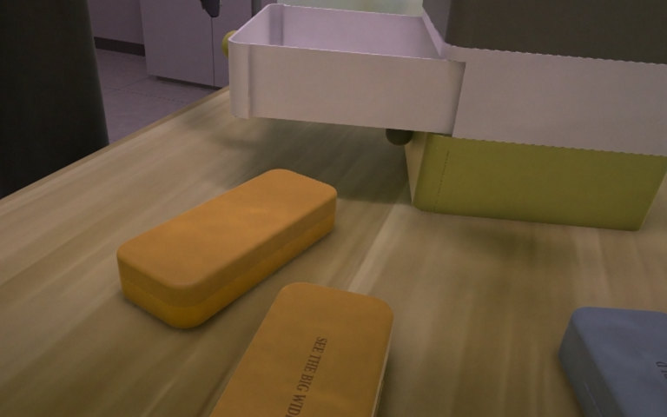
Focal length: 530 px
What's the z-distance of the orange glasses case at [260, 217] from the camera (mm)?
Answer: The camera sees the orange glasses case at [260, 217] at a depth of 370 millimetres.
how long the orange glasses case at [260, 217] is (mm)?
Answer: The true length of the orange glasses case at [260, 217], not its pixel size, is 163 millimetres.
